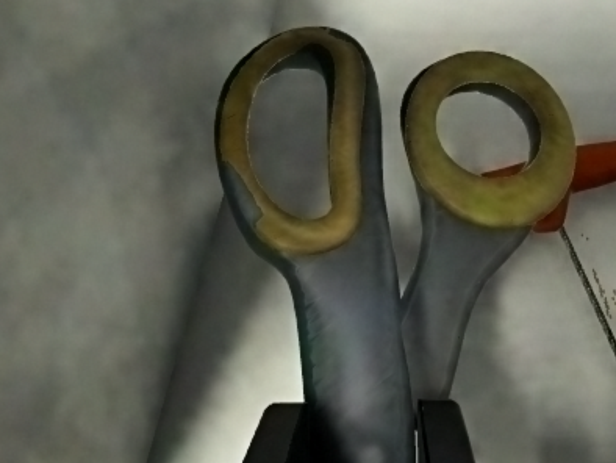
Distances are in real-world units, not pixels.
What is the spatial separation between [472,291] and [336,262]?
2.8 centimetres

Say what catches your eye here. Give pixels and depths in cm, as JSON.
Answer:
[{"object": "scissors", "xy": [407, 354], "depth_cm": 8.1}]

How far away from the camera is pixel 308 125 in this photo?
8.02 inches

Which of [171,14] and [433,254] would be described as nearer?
[433,254]

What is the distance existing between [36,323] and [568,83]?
0.204 meters

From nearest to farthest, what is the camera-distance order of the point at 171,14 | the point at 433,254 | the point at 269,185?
the point at 433,254 < the point at 171,14 < the point at 269,185

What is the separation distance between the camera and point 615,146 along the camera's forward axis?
14.6cm

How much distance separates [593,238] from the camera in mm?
148

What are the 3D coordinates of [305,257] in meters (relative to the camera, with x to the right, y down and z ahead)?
(0.001, 0.005, 0.091)

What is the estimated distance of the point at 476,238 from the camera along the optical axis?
0.089 metres

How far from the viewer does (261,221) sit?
95 mm

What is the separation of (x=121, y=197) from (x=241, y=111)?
0.054 metres

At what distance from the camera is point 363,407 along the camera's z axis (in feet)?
0.253

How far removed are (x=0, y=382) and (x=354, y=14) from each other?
206 mm

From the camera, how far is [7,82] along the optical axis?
0.108m

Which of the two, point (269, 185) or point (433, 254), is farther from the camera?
point (269, 185)

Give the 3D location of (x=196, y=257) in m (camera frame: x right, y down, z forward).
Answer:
(-0.040, 0.009, 0.184)

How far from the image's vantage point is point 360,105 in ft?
0.349
